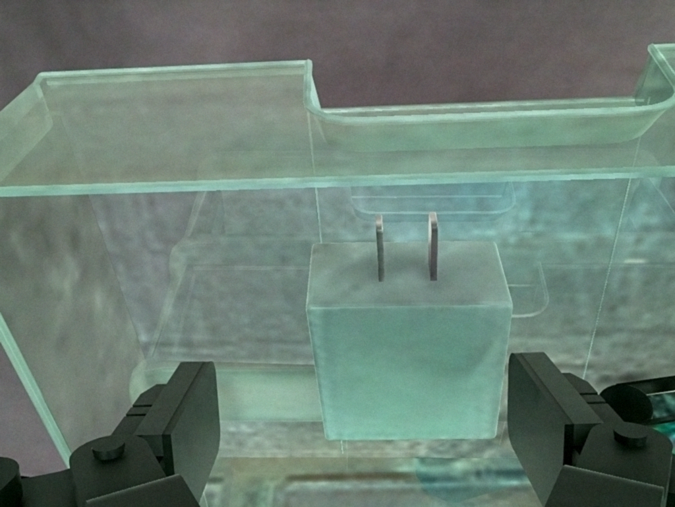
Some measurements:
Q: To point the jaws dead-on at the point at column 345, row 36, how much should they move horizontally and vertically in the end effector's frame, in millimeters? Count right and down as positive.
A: (-4, -93)
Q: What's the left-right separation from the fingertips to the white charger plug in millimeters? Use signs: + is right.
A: +19
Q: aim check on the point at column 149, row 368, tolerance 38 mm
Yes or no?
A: No.
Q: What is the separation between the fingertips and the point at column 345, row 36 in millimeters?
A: 172
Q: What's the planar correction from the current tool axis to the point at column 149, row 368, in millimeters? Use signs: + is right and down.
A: (-65, +15)
